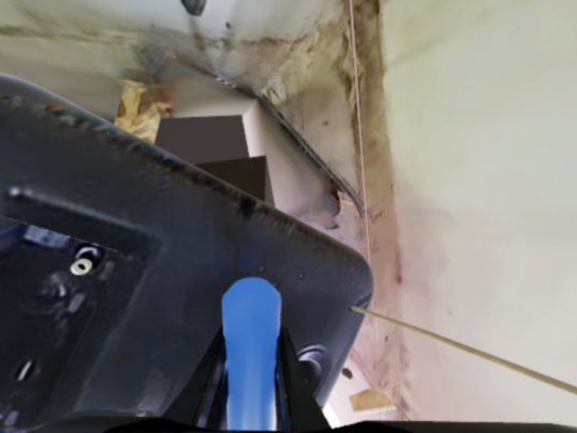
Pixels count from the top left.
In camera coordinates, the point at 262,289 has a depth of 3.7 in.
The point at 73,176 has a depth from the camera of 3.1 in.
The point at 5,414 sits 3.5 in from the camera.
Going straight from the point at 73,176 to the point at 247,401 covers 5.0 in.
